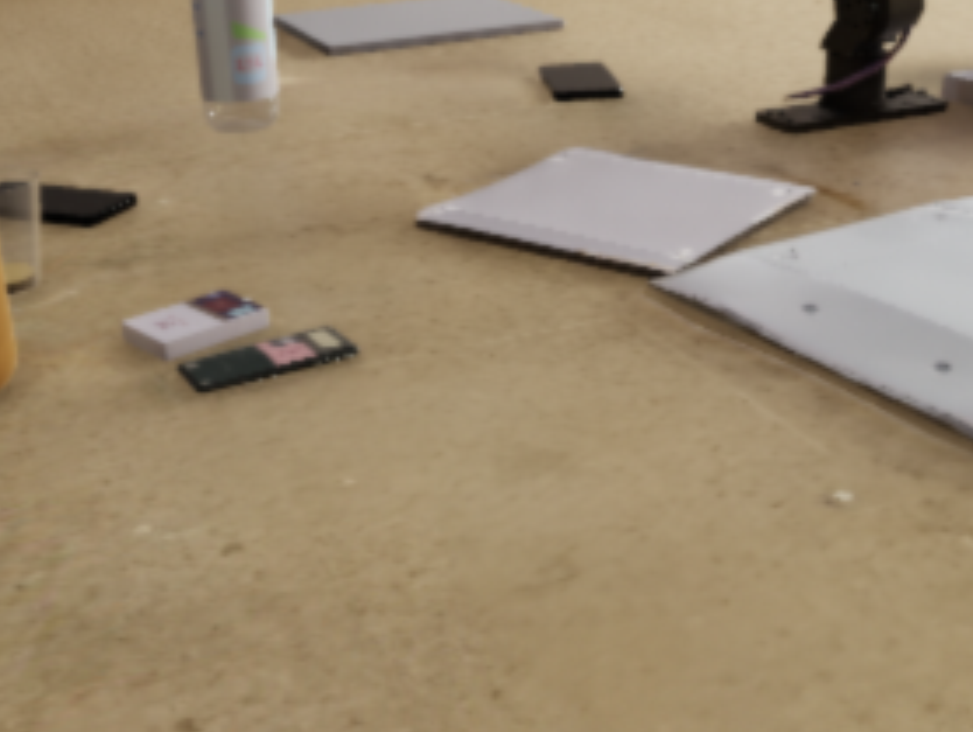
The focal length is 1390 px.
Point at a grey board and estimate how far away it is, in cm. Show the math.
Location: (309, 26)
Edges: (294, 36), (531, 10)
Span in pixels = √((531 − 294)² + (36 − 10)²) = 238 px
True span ≈ 36.0 cm
Depth = focal length × true span / span in pixels = 1390 × 36.0 / 238 = 210.3 cm
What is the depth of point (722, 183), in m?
1.241
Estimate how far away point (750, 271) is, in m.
1.034
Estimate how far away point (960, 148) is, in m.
1.359
